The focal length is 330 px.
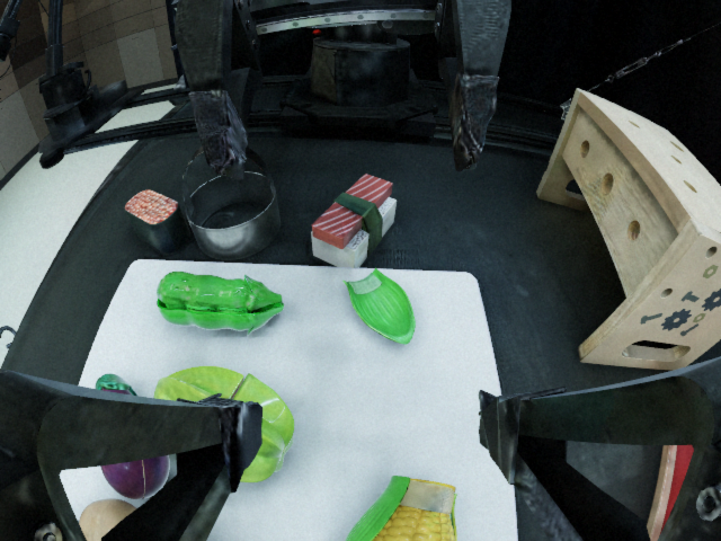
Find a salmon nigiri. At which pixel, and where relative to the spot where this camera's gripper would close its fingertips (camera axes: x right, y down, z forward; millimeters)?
(362, 230), offset (-2, -73, 133)

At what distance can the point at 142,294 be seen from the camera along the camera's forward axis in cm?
20.2

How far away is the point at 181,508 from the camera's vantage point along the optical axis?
1.92 inches

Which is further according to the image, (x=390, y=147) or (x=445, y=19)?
(x=390, y=147)

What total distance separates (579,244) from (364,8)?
28.1 centimetres

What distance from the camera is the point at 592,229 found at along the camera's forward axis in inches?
11.36

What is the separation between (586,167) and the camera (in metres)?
0.22

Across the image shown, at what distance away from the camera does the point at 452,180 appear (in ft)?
1.05

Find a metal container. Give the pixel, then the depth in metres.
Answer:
[251, 233], 0.228 metres

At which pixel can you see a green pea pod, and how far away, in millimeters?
(195,298), 170 millimeters

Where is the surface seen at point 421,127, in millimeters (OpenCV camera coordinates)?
(72, -167, 353)

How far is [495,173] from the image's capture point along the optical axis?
0.34 meters

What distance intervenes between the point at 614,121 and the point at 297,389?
285 mm

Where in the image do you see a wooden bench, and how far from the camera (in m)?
(678, 276), 0.114 m

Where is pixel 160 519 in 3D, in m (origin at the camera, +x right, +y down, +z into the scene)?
(-0.041, 0.051, 0.044)

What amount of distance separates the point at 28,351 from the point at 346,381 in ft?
0.88

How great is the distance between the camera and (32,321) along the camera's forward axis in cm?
18.2

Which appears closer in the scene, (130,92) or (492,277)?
(492,277)

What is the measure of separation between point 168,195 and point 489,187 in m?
0.34

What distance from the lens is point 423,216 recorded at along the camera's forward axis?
0.918 ft
